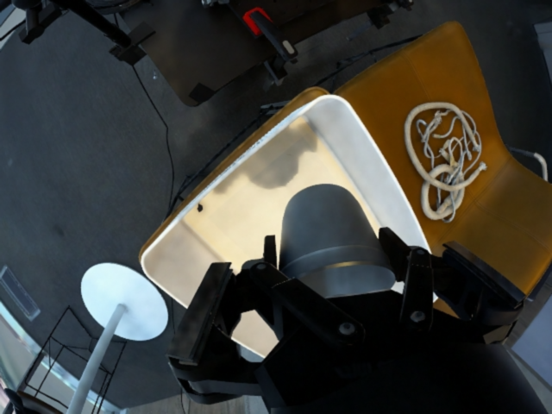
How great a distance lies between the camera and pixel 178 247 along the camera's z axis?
340mm

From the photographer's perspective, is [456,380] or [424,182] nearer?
[456,380]

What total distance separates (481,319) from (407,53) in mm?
533

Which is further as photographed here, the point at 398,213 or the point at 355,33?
the point at 355,33

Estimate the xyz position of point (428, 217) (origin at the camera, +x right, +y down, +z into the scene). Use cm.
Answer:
(34.8, 2.5, 48.8)

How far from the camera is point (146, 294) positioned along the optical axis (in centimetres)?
118.0

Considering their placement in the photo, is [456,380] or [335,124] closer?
[456,380]

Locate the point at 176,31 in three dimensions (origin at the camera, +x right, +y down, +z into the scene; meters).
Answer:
(-0.149, -0.263, 0.282)

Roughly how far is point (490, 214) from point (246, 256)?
591 millimetres

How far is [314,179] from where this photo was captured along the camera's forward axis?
0.405 meters

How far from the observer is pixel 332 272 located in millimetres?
187

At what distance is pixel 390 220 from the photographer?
0.374 m

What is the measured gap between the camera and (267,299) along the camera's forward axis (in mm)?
116

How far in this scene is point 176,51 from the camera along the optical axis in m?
0.292

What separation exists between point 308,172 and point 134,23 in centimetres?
38.2

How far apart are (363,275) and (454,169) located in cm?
49.1

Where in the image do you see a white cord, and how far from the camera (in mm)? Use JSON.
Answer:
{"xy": [450, 141], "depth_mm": 429}

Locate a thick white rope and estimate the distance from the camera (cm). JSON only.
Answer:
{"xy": [440, 212], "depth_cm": 45.8}

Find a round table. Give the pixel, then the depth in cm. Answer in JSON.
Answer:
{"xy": [110, 291], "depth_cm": 113.9}

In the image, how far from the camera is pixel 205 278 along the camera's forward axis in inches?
3.96
